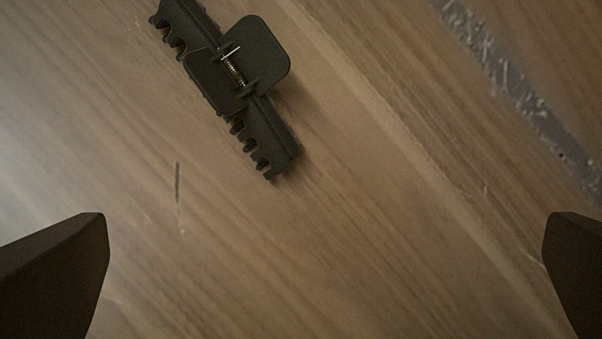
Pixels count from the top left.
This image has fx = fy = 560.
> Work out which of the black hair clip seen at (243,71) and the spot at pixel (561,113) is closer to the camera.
black hair clip seen at (243,71)
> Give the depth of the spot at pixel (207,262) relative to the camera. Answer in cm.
30.1
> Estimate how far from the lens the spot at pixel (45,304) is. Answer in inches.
3.3
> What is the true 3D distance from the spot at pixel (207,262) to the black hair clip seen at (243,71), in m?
0.103
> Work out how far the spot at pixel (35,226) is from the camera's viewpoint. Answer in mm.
282
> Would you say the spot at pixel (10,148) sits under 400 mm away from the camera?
Yes.
